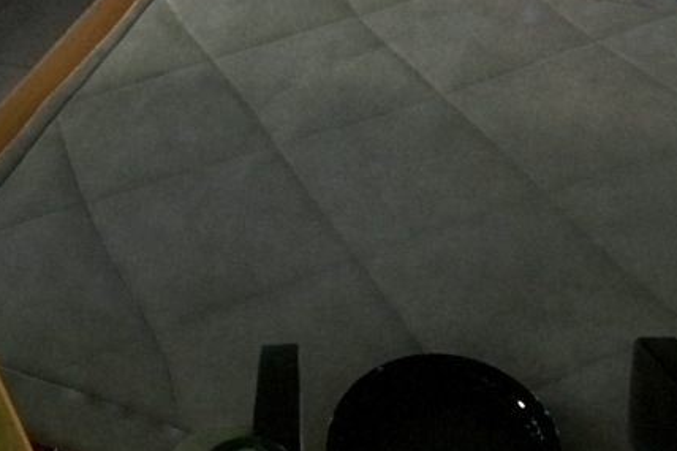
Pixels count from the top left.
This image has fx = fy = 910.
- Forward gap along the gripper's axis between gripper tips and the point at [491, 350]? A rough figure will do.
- Around 3 centimetres.
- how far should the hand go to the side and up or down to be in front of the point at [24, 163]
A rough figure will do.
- Left by 11 centimetres and up by 2 centimetres.
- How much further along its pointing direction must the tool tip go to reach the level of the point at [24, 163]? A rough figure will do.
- Around 10 centimetres.
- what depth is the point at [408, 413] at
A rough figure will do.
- Around 19 centimetres.
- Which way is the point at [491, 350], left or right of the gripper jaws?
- Right.
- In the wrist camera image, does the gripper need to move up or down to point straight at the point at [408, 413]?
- Down.
